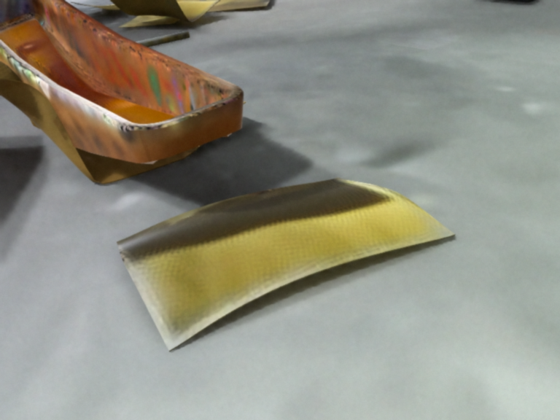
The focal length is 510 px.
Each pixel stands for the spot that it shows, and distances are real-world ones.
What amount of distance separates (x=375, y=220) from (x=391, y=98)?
0.411ft

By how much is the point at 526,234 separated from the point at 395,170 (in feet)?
0.176

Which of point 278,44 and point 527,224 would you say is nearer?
point 527,224

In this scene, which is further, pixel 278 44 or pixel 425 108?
pixel 278 44

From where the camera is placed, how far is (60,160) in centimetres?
21.9

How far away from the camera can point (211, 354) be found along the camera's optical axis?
115 mm

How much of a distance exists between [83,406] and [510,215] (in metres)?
0.127

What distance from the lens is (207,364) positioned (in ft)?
0.370

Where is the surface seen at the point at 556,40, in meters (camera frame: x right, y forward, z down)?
(0.175, 0.322, -0.107)

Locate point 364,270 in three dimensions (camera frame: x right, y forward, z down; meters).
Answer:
(0.023, 0.137, 0.016)

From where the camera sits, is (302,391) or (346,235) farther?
(346,235)

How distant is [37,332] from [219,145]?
11.5 centimetres

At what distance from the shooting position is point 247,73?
31.5 cm

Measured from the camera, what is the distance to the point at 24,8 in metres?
0.312

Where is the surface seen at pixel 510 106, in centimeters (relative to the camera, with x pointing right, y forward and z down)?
(10.4, 23.1, -4.7)

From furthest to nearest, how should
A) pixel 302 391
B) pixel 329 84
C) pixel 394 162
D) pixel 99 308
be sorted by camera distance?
pixel 329 84 > pixel 394 162 > pixel 99 308 > pixel 302 391

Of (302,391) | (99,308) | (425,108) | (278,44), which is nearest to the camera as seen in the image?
(302,391)

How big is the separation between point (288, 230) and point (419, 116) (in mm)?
119

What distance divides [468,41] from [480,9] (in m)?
0.112

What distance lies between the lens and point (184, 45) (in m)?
0.399

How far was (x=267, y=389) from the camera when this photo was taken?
4.15 inches

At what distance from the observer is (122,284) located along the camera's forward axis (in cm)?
14.0

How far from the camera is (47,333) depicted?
12.6cm
